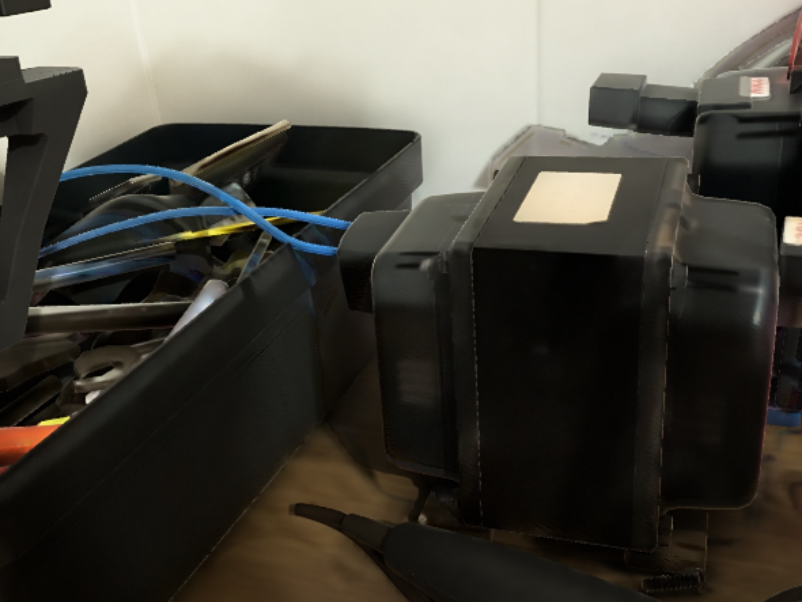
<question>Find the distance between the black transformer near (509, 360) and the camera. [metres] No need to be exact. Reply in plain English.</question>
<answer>The camera is 0.32 m from the black transformer near (509, 360).</answer>
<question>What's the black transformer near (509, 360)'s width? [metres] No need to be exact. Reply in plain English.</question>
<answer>Approximately 0.15 m.</answer>
